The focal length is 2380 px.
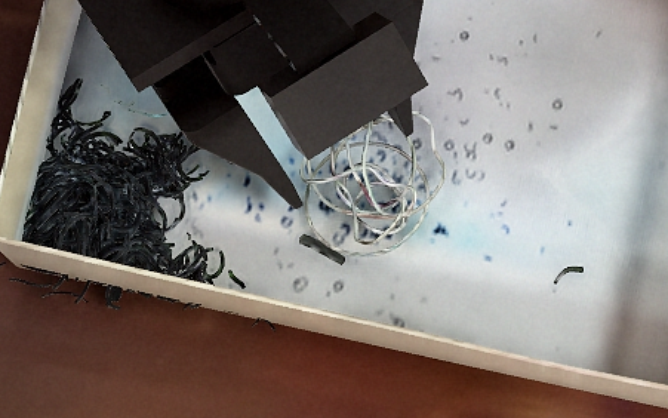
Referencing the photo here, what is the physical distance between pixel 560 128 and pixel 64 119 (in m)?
0.179

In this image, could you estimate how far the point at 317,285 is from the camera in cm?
85.0

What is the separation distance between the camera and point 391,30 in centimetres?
69.6

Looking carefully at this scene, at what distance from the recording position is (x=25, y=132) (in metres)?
0.825

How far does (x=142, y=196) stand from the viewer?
0.852 m

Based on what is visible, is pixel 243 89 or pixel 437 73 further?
pixel 437 73

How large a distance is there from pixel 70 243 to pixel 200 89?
0.100 m

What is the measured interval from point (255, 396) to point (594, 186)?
0.143 m

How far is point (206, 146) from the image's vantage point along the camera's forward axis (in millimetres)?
770

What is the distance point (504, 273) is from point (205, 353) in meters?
0.110

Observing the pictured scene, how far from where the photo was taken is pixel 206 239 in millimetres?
855

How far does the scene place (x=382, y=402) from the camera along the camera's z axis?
2.771ft

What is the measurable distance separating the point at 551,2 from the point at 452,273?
0.106m

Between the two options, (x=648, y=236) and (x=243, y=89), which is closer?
(x=243, y=89)

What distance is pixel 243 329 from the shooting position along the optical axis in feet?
2.793

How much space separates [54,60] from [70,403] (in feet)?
0.401

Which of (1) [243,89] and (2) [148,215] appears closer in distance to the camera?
(1) [243,89]

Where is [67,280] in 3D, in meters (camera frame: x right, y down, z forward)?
(-0.095, 0.026, 0.848)

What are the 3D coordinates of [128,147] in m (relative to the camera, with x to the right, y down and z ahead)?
(-0.074, -0.022, 0.861)

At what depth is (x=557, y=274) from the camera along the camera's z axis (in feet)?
2.780

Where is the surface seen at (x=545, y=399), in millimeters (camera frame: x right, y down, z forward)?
(75, 67, 843)
